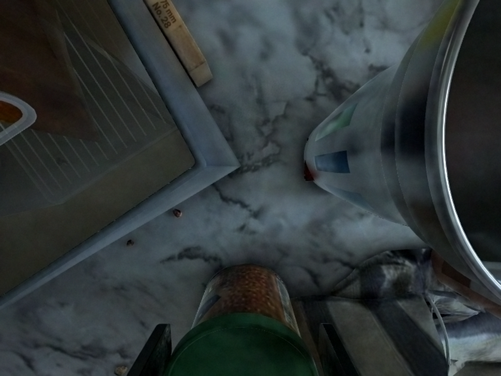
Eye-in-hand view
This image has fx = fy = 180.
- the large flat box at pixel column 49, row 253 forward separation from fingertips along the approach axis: 4.9 cm
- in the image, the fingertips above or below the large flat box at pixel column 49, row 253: below
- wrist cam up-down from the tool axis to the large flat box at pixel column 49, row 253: 1.9 cm up
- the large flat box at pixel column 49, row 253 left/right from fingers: 18.1 cm left
